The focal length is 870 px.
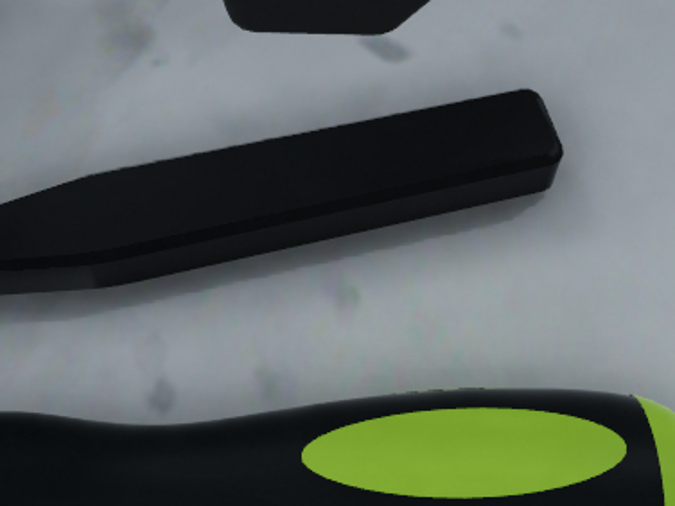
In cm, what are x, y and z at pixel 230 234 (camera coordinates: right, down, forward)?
(-1.7, -0.3, 13.6)

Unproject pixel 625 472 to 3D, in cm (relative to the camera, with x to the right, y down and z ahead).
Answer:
(3.3, 2.5, 9.9)

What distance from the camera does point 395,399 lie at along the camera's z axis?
11.0 cm

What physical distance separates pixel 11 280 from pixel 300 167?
4.8 centimetres

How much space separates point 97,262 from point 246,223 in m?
0.023

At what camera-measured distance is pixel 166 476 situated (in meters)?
0.106

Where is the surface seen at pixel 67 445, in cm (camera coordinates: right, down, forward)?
(-3.3, 2.4, 10.9)

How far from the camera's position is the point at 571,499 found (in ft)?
0.321

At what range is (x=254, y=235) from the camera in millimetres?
138

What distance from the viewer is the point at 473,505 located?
0.098m

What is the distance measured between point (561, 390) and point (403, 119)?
0.178 feet

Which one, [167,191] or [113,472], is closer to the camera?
[113,472]

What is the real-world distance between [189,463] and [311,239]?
1.88 inches

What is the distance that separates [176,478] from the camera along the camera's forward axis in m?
0.106

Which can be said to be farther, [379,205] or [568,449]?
[379,205]

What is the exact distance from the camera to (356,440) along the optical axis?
0.104 metres

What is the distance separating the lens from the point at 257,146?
14.2cm

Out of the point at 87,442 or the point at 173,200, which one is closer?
the point at 87,442

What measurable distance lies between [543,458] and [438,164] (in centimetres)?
5.5

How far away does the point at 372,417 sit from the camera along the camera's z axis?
10.7 centimetres
